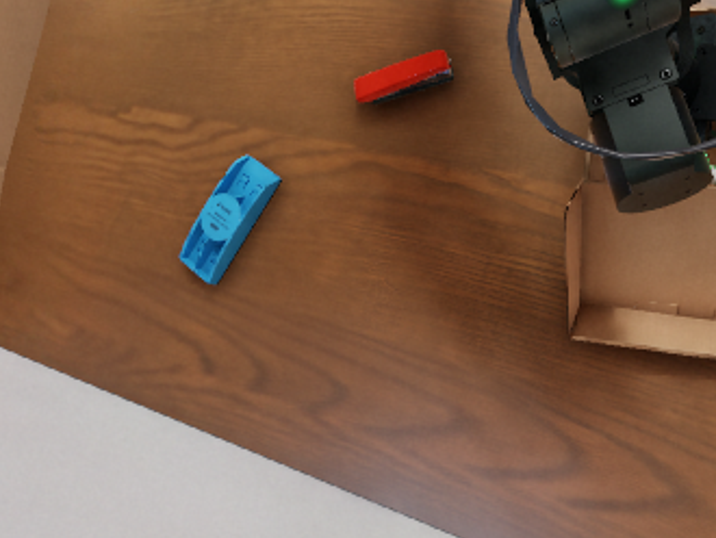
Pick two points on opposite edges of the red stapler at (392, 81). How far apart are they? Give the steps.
Real size ≈ 10.2 cm
Opposite edges: (356, 93), (450, 63)
Size in pixels = √((450 − 356)² + (93 − 63)²) = 99 px
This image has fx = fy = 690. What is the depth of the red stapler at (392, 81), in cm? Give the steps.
Distance from the camera = focal length × real size ÷ size in pixels = 690 × 10.2 ÷ 99 = 71.1 cm
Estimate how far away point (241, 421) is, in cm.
76.7
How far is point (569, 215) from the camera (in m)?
0.536
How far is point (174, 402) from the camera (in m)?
0.805
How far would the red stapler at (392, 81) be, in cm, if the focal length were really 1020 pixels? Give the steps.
Distance from the camera = focal length × real size ÷ size in pixels = 1020 × 10.2 ÷ 99 = 105.1 cm
